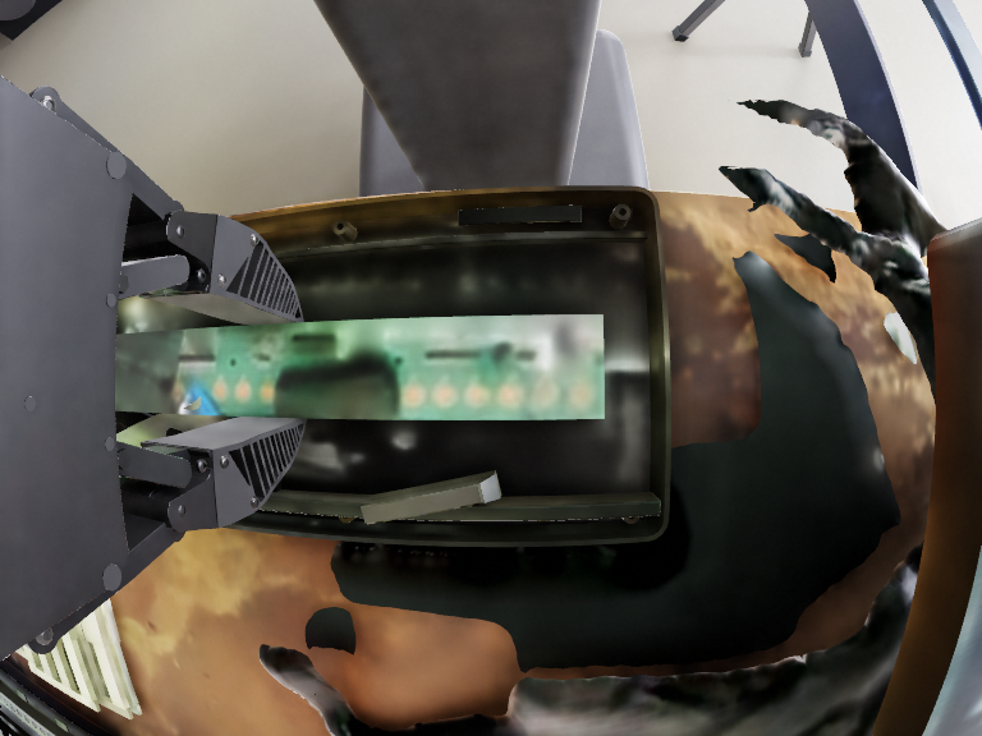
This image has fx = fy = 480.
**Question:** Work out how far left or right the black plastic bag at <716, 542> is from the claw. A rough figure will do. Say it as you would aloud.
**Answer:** seventeen centimetres right

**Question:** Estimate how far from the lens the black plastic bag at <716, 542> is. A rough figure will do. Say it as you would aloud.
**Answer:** seventeen centimetres

